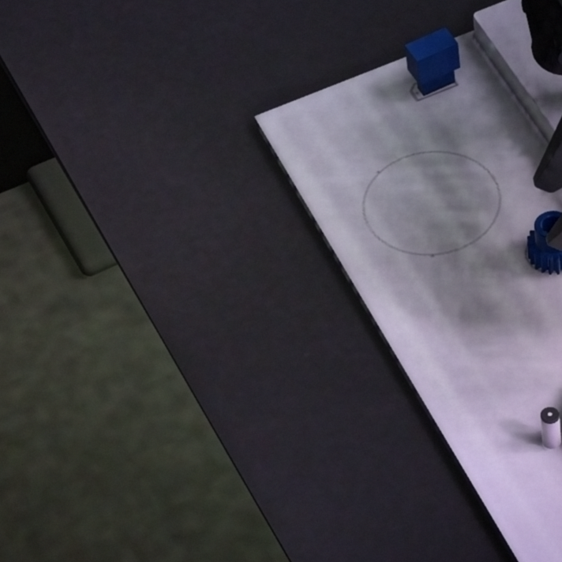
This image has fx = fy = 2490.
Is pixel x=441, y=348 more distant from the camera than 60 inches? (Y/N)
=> N.
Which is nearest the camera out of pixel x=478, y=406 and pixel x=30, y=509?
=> Looking at pixel x=478, y=406 and pixel x=30, y=509, what sits nearer the lens is pixel x=478, y=406.
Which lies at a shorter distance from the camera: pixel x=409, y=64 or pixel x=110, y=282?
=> Of pixel x=409, y=64 and pixel x=110, y=282, the camera is closer to pixel x=409, y=64.
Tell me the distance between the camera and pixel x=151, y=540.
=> The camera depth at pixel x=151, y=540 is 81.2 inches.
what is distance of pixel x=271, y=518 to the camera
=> Pixel x=271, y=518 is at a depth of 40.1 inches.
